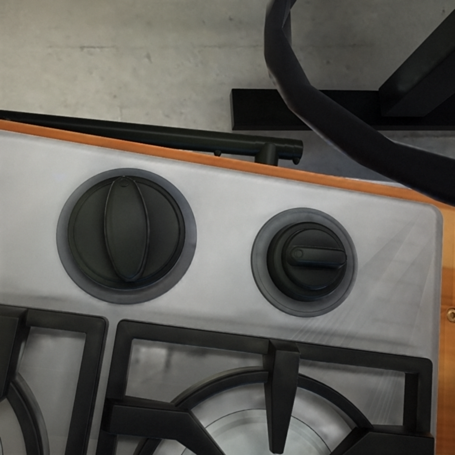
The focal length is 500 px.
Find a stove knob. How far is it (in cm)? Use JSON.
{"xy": [111, 218], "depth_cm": 19.5}
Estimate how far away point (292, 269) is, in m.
0.212
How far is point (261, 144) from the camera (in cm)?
31.5
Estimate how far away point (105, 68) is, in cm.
85.1
